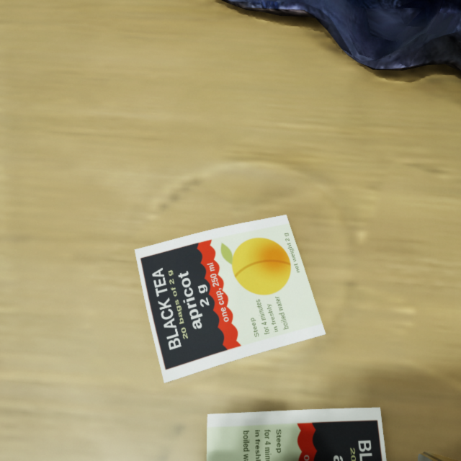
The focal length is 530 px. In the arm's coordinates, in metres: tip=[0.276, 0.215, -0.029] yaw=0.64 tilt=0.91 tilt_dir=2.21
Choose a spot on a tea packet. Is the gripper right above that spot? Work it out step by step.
Tea packet: pixel (227, 277)
Spot straight below the gripper: below the picture
Error right in the picture ≈ -0.022 m
Error up in the picture ≈ 0.074 m
Picture right, in the arm's axes = (cos(yaw), sin(yaw)) = (cos(0.64), sin(0.64)) = (0.802, 0.597)
Picture up, in the arm's axes = (-sin(yaw), cos(yaw)) = (-0.597, 0.802)
Move = error right × picture right + error up × picture up = -0.022 × (0.802, 0.597) + 0.074 × (-0.597, 0.802) = (-0.062, 0.046) m
Target = tip + move = (0.276, 0.215) + (-0.062, 0.046) = (0.214, 0.261) m
Length of the move = √((-0.062)² + 0.046²) = 0.077 m
Lined up (within 0.02 m)? 0.077 ≥ 0.02, so no
